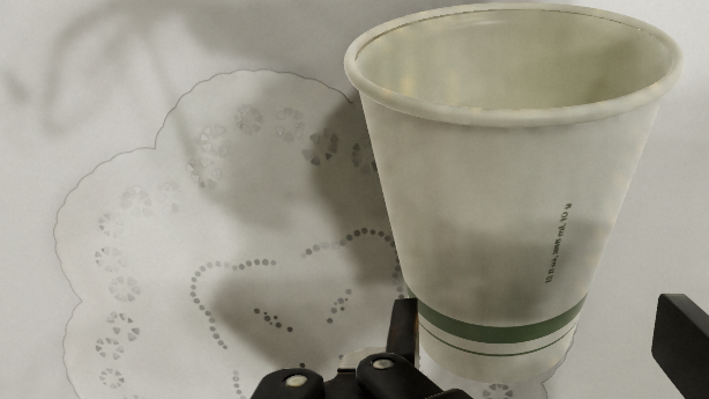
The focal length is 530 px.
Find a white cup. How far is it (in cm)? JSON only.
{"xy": [479, 234], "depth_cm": 13.9}
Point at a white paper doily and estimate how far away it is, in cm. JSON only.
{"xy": [256, 170], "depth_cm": 22.7}
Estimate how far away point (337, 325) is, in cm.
25.1
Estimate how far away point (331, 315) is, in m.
0.249
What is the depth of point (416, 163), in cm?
13.2
